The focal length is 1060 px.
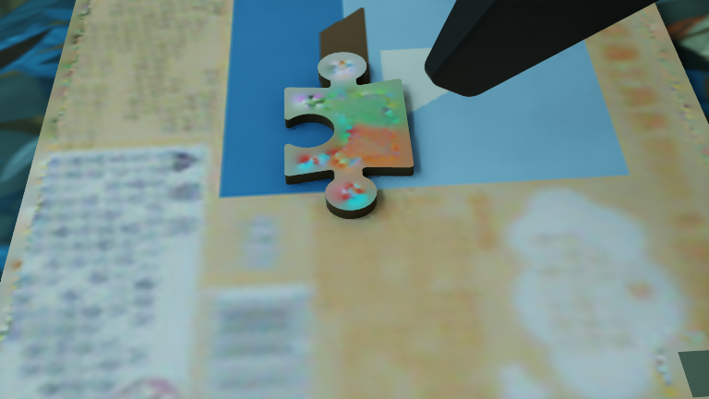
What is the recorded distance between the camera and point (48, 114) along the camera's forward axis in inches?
9.41

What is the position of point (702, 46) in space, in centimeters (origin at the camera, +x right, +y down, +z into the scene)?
(8.5, -3.7, 25.8)

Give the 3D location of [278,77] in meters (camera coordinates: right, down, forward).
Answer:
(-0.018, -0.028, 0.246)

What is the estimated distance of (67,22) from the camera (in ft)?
0.904

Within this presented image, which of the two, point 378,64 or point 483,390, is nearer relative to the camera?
point 483,390

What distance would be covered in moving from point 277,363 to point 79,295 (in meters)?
0.042

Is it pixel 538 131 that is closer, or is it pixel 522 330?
pixel 522 330

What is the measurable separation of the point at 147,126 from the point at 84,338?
60mm

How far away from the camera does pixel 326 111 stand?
23.2 centimetres

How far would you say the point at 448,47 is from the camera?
169mm

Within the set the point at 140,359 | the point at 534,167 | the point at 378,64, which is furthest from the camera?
the point at 378,64

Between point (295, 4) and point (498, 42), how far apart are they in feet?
0.358

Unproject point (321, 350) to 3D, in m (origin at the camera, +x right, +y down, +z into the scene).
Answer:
(-0.006, 0.027, 0.188)

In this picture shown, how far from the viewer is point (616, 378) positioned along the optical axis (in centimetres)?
18.1

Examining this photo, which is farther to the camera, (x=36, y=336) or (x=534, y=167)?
(x=534, y=167)

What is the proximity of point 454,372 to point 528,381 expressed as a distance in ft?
0.042

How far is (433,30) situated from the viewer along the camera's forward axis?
25.7 cm

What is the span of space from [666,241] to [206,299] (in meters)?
0.089

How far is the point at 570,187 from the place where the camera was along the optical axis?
216mm

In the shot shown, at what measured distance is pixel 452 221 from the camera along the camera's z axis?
0.688 feet

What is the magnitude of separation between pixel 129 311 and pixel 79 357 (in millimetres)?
13

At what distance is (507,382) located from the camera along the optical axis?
0.181m

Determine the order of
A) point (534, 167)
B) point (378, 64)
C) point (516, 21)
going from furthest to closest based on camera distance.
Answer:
1. point (378, 64)
2. point (534, 167)
3. point (516, 21)
